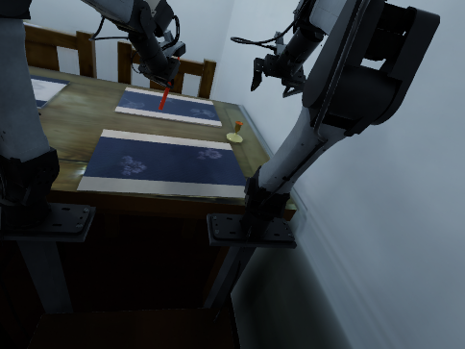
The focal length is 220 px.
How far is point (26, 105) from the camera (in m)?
0.321
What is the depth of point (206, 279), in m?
1.192
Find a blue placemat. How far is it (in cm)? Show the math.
Position in the image: (154, 154)
Endpoints: (90, 159), (240, 166)
Size in pixels = sqrt((240 - 90)**2 + (166 - 159)**2) = 150 px
Actual size ~ 45.1 cm
Distance from the camera = focal length * actual size / size in pixels = 220 * 45.1 / 150 = 66.1 cm
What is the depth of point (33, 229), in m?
0.402
